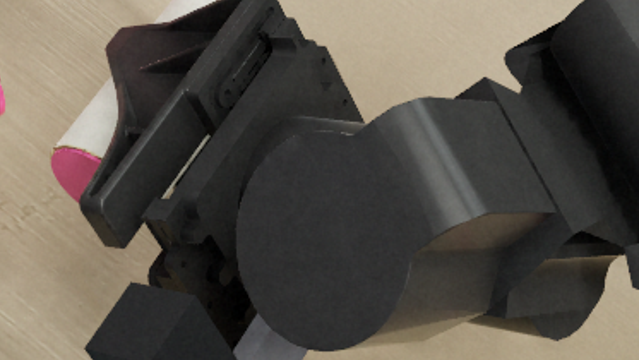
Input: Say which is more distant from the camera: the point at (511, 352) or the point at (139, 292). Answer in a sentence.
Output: The point at (511, 352) is more distant.
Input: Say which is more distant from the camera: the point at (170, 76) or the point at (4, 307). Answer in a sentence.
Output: The point at (4, 307) is more distant.
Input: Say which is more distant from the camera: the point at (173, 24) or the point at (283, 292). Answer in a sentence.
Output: The point at (173, 24) is more distant.
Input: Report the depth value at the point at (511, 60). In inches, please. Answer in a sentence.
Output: That's 19 inches.
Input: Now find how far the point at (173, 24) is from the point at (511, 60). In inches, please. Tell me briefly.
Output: 6 inches
